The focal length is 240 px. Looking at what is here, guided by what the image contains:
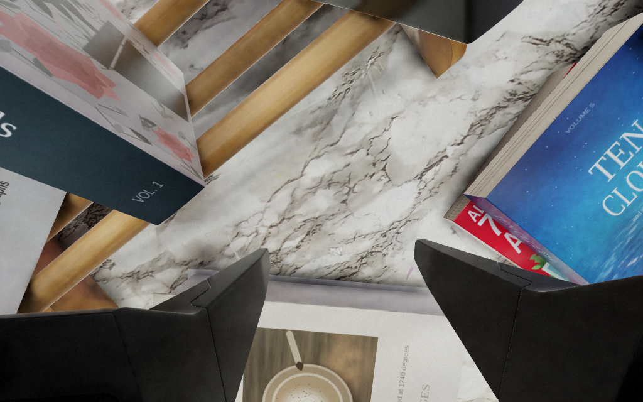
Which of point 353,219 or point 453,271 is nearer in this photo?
point 453,271

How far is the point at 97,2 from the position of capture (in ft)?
0.357

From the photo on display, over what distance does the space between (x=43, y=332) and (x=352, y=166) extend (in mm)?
177

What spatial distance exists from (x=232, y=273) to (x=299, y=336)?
0.381ft

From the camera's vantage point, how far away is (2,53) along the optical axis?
0.152ft

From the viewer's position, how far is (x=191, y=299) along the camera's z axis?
0.201ft

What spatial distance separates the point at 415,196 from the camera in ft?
0.635

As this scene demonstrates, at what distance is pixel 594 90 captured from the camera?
0.457ft

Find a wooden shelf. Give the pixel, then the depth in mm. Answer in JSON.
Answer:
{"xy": [300, 70], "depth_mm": 94}

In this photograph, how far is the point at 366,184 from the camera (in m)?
0.193

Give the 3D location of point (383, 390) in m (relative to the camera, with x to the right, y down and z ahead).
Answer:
(0.045, 0.137, 0.171)

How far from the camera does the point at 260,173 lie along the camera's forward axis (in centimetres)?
19.4

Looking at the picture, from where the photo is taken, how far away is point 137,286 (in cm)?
21.0

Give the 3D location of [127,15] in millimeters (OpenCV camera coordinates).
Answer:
(-147, -141, 180)

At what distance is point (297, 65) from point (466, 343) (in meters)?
0.118

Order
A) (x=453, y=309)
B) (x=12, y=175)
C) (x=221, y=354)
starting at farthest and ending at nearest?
(x=12, y=175) > (x=453, y=309) > (x=221, y=354)

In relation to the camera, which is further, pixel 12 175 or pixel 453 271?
pixel 12 175

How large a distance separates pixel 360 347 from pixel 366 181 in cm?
12.3
